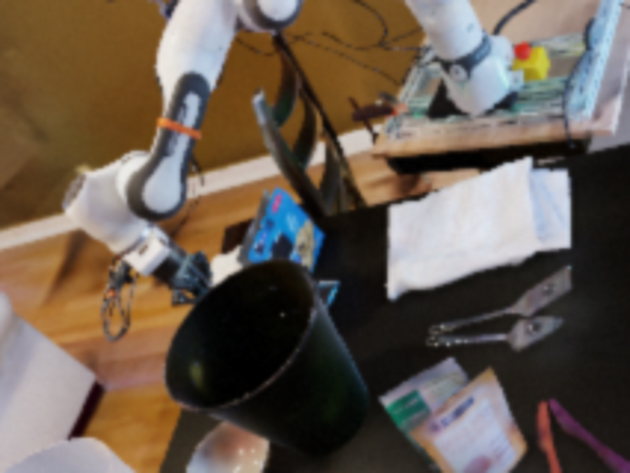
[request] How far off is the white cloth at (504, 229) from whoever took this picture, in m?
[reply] 1.41 meters
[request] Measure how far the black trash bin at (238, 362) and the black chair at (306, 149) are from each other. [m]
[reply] 0.65 meters
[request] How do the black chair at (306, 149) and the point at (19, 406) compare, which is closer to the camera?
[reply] the black chair at (306, 149)
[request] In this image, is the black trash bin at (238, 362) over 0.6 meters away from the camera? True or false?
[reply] true
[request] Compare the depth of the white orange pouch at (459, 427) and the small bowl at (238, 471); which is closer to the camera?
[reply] the white orange pouch
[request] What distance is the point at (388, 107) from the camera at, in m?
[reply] 1.81 meters
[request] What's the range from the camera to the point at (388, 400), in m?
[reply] 1.07 meters
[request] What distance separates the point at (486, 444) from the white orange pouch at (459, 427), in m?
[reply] 0.06 meters
